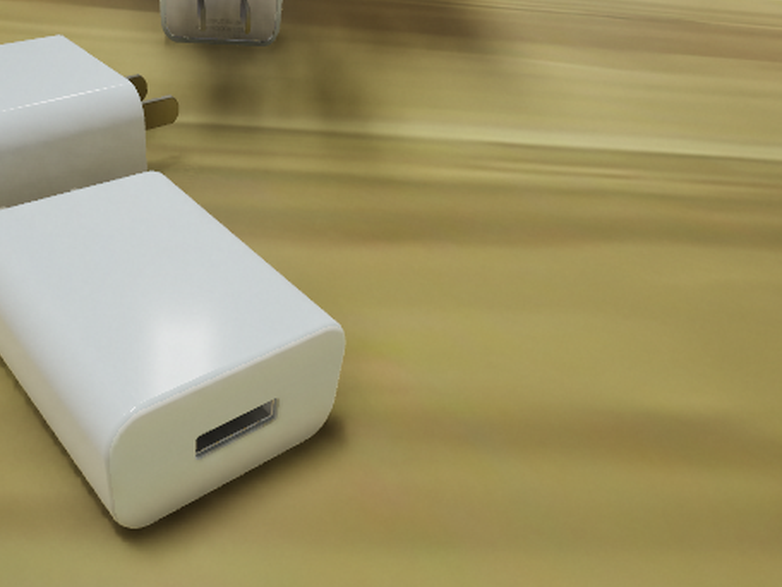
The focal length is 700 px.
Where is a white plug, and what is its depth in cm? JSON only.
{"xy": [72, 309], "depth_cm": 8.7}
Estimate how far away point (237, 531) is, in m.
0.093
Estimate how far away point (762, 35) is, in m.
0.282
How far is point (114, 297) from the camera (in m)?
0.090
